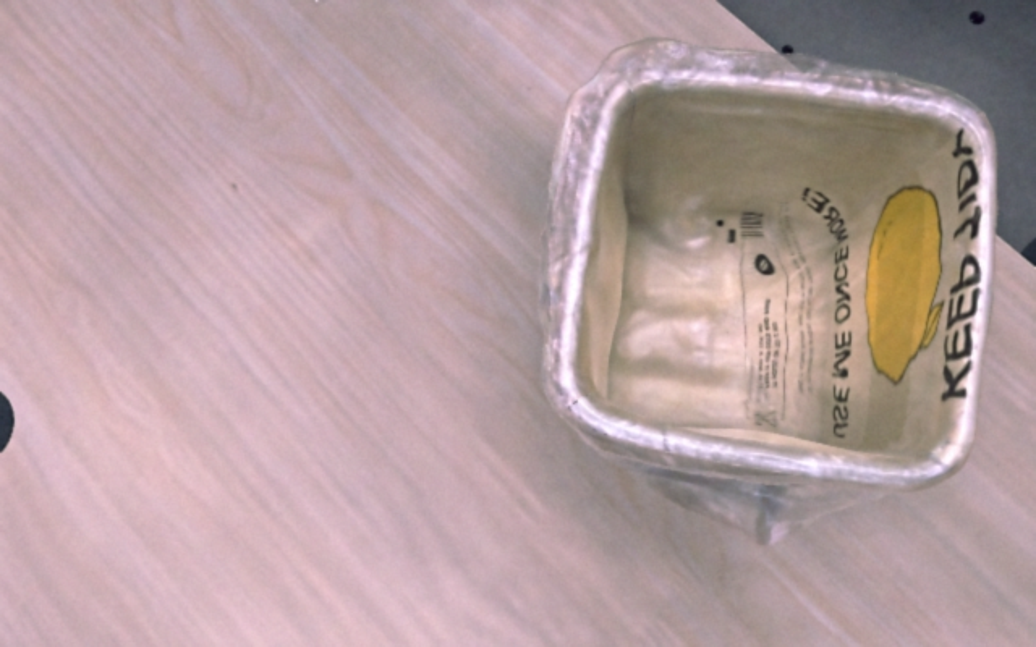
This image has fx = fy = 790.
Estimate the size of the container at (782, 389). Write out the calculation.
Physical span ≈ 19.9 cm
Opposite edges: (734, 528), (793, 53)
Apparent span = √((793 − 734)² + (528 − 53)²) = 479 px
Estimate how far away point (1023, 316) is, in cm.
43.6
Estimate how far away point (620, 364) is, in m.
0.440
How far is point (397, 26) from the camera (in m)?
0.509
